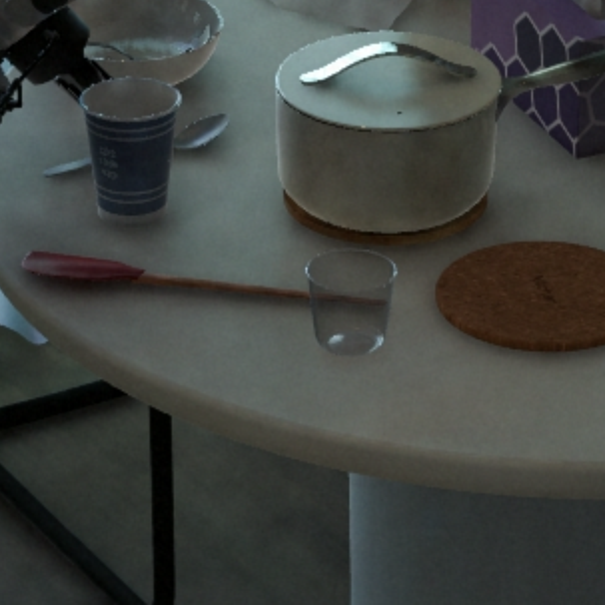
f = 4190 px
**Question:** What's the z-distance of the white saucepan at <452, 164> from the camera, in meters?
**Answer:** 3.70 m

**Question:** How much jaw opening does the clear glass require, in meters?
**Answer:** 0.07 m

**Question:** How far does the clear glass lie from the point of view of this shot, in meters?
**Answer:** 3.52 m

